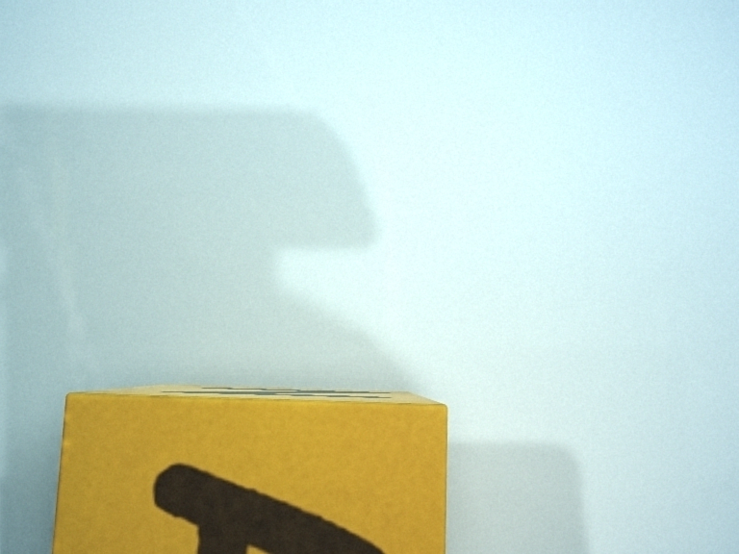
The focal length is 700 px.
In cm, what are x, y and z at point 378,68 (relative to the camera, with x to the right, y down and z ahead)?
(0.2, -4.5, 14.9)

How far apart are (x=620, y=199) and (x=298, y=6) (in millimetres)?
80

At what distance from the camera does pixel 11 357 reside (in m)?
0.138

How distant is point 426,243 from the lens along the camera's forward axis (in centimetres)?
14.4

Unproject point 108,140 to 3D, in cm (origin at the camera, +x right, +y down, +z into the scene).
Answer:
(-5.4, -2.8, 14.5)

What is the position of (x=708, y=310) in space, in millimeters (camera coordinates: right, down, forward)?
(71, 7, 145)

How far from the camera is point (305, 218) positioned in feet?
0.472

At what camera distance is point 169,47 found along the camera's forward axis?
0.485 ft

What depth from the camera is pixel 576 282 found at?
0.474 feet

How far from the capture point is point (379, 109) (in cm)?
14.8

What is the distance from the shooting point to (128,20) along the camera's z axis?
0.148 m

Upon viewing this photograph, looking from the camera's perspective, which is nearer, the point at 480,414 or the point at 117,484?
the point at 117,484

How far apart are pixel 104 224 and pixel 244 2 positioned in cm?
5.6

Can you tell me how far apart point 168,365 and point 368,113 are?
0.066 meters

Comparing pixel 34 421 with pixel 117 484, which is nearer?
pixel 117 484

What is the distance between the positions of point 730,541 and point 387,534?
0.089 metres

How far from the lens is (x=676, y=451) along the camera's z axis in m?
0.141

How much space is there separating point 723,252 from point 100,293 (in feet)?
0.424

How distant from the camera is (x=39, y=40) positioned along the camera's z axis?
0.482 feet

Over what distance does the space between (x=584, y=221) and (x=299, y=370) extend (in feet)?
0.220
